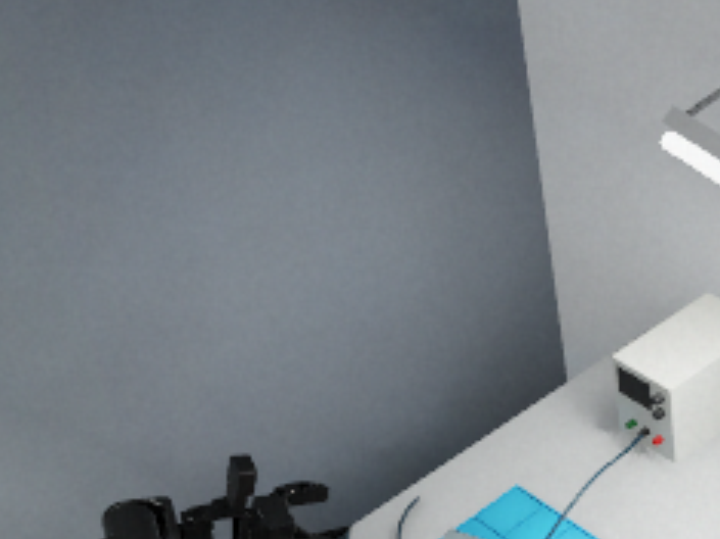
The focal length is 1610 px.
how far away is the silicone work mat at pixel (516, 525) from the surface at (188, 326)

roughly 0.62 m

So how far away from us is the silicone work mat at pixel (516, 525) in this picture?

2.50 m or so.

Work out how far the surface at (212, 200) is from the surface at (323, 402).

I get 0.50 m.

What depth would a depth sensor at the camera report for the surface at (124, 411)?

2.60 m or so.

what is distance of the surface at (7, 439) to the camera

The camera is 2.48 m from the surface at (7, 439).

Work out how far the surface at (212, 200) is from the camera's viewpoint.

I'd say 2.55 m.

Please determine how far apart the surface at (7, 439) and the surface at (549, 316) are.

They're about 1.16 m apart.

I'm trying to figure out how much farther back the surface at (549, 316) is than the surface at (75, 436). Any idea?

0.61 m, approximately.

